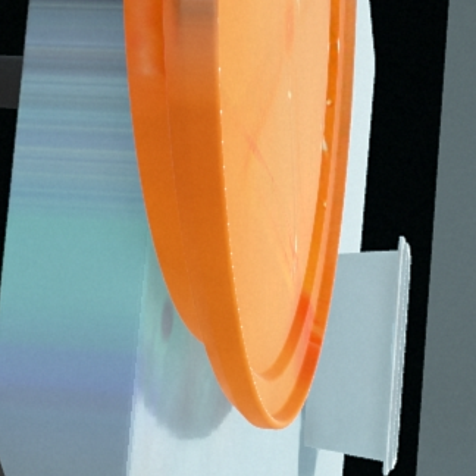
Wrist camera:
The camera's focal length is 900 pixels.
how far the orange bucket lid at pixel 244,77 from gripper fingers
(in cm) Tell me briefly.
9.9 centimeters away.
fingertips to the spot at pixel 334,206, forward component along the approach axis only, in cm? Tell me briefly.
19.9 centimeters ahead.
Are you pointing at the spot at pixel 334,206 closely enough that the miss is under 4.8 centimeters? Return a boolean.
false
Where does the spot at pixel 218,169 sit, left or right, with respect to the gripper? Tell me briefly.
Looks like left.
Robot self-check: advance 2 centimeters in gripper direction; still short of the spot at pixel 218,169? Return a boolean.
true
